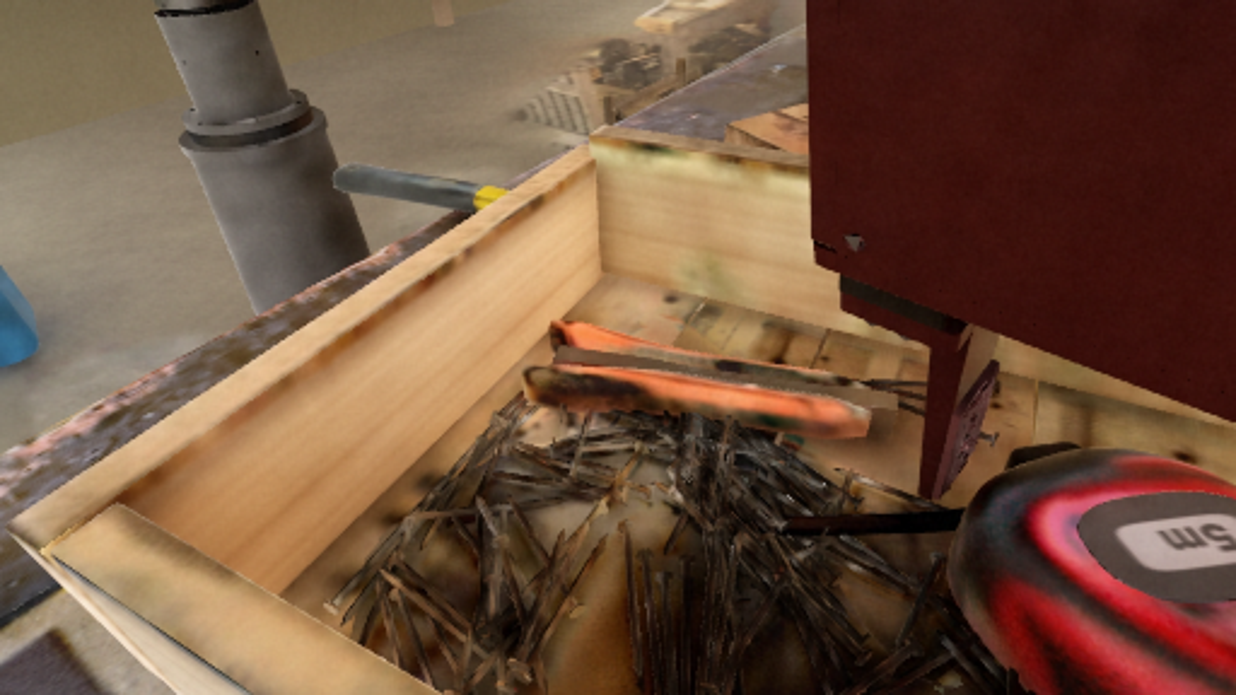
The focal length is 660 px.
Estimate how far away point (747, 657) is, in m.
0.172
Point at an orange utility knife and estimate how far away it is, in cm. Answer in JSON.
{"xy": [621, 368], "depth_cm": 25.5}
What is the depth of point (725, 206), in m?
0.276
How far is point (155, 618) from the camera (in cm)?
12.2
